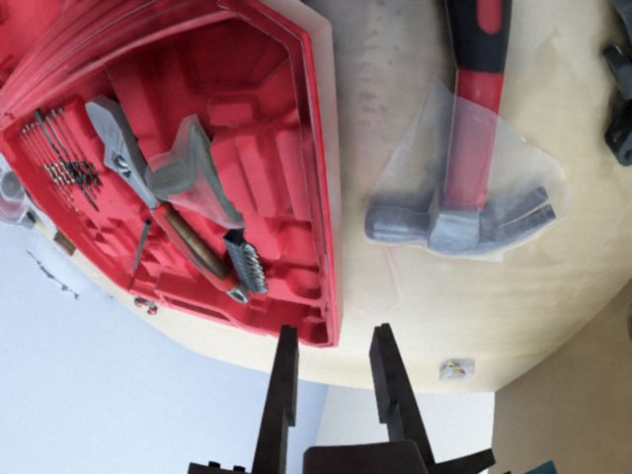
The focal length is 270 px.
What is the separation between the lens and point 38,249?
1.309 feet

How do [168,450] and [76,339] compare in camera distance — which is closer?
[76,339]

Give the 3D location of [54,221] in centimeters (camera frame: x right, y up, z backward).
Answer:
(-27.9, 1.6, -19.8)

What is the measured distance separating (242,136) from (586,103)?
0.156 metres

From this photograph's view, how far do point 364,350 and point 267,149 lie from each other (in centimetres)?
35.0

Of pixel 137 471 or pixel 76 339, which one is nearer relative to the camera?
pixel 76 339

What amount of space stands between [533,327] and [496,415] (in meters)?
0.496

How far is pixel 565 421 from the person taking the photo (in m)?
0.197

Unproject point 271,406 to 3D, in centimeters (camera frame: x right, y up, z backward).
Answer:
(-1.6, -6.1, -8.5)

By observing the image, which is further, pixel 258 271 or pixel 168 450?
pixel 168 450

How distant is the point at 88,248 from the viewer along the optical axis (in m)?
0.247

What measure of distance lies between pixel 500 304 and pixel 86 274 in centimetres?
82.0

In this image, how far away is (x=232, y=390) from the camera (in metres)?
1.194

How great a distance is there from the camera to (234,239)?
17.0 cm

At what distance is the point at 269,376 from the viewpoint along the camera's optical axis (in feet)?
5.228

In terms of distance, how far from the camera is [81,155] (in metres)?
0.139

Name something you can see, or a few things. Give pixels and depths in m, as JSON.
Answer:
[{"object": "black screwdriver bit strip", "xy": [249, 278], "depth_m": 0.203}]

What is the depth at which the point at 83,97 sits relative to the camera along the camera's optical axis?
11.0 cm
